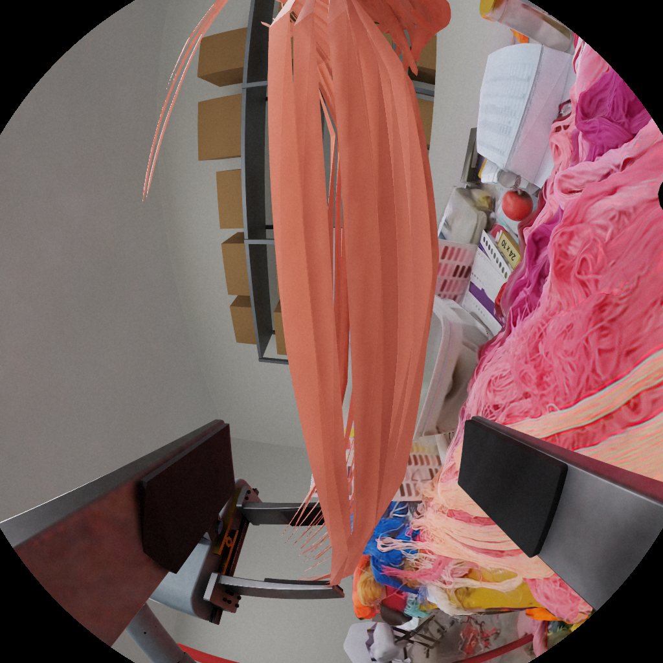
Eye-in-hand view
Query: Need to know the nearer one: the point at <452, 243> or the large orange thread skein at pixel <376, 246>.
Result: The large orange thread skein at pixel <376, 246>
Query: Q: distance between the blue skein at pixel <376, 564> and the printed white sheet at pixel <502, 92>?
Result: Around 94.2 cm
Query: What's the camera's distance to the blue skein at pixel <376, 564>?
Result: Around 45.6 cm
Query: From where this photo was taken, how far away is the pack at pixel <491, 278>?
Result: Around 41.1 cm
